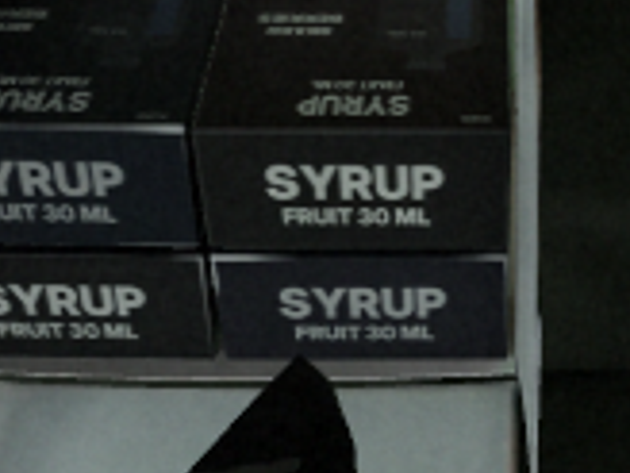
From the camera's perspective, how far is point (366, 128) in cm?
24.3

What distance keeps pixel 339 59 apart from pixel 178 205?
0.04m

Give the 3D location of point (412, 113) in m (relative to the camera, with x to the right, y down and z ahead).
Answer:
(0.016, -0.020, 0.245)

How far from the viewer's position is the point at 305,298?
0.27 metres

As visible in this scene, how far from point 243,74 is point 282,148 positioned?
18mm

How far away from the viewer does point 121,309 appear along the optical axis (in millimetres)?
273

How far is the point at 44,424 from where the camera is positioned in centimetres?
28.0

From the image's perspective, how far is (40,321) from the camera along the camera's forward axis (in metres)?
0.28

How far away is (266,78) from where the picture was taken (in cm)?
25.6

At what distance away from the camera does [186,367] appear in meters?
0.28

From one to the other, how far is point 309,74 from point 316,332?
0.157 ft

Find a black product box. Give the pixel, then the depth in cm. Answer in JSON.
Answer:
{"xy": [393, 136], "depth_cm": 24.3}

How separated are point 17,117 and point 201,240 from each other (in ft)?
0.13

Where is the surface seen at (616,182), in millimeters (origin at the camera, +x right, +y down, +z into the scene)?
(76, -13, 372)

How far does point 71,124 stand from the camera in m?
0.25
